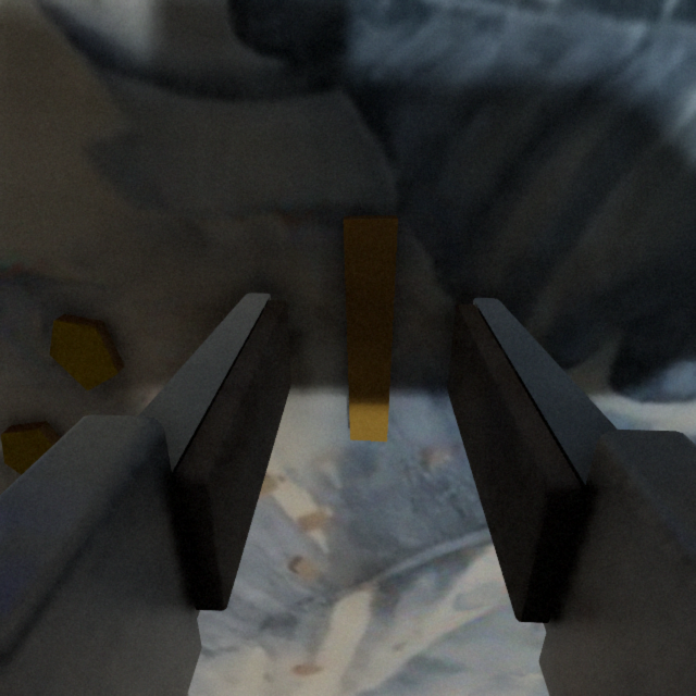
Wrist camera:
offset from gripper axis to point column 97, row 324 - left by 5.3 cm, up by 0.1 cm
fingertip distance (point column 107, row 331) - 5.3 cm
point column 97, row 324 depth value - 9.6 cm
